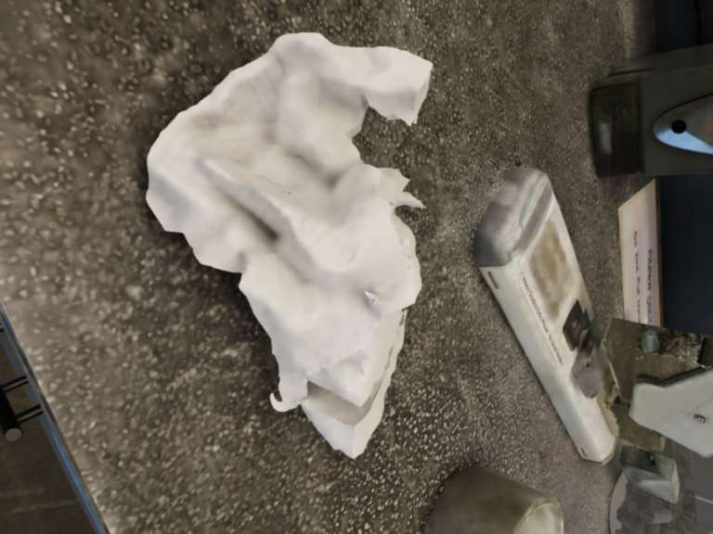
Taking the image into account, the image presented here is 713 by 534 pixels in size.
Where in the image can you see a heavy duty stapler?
[589,372]

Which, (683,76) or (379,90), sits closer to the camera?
(379,90)

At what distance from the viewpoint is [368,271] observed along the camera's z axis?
0.381 ft

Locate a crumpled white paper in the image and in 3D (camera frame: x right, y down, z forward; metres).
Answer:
(211, 174), at (-0.041, -0.026, 0.127)

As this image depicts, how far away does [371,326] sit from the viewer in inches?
5.19

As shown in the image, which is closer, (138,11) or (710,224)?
(138,11)

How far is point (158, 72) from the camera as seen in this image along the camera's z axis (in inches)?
5.97

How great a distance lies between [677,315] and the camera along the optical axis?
585 mm

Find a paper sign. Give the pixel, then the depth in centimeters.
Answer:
(638,276), 50.8 centimeters

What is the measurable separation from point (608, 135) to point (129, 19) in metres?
0.380

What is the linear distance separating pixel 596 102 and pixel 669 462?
1.114ft

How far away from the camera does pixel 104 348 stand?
146 mm

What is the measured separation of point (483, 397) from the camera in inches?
12.02

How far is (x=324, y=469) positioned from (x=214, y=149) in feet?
0.502

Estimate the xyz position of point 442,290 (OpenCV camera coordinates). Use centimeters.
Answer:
(5.0, 1.4, 26.7)

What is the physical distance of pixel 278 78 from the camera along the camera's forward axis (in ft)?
0.442

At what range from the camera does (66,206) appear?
13.7 centimetres

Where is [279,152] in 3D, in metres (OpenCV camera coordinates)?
(-0.027, -0.040, 0.160)

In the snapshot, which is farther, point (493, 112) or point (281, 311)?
point (493, 112)

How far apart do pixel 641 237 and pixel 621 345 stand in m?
0.249
